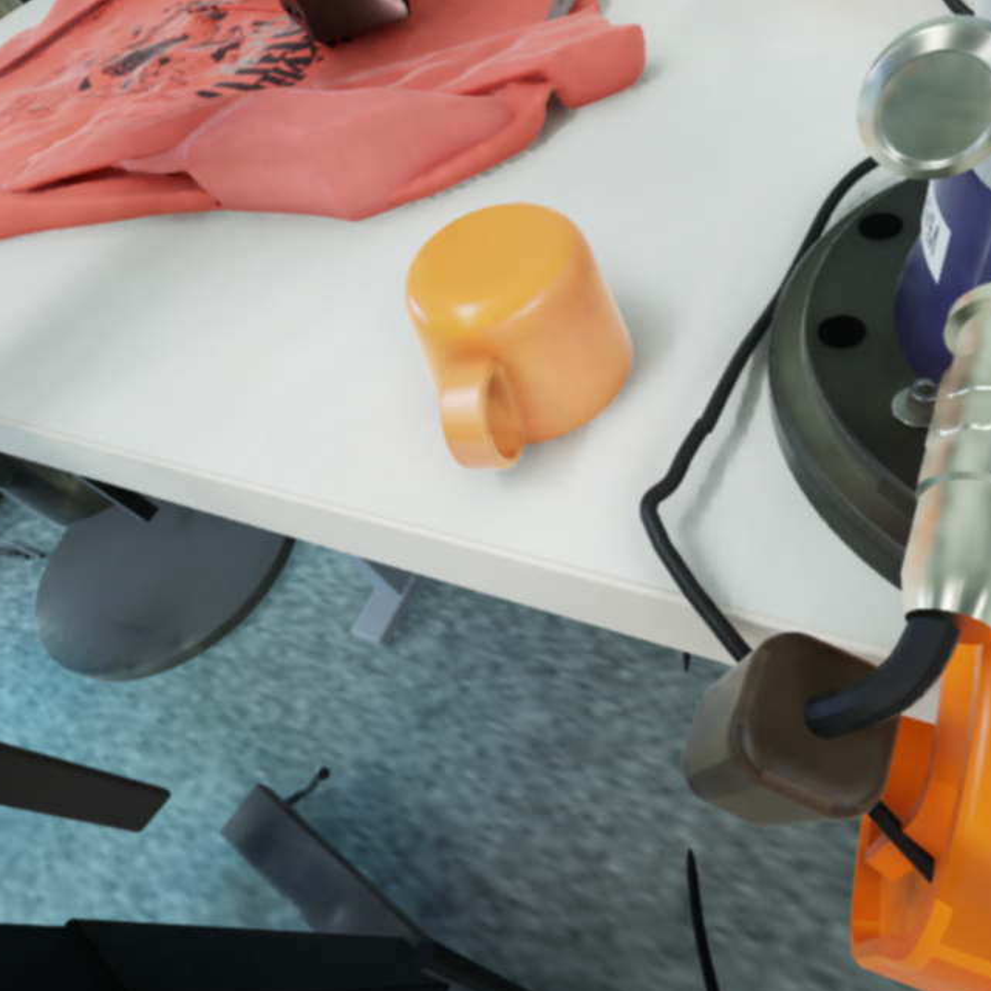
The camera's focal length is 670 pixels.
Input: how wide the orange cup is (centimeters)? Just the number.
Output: 5.2
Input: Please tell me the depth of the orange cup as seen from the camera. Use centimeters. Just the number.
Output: 15.6
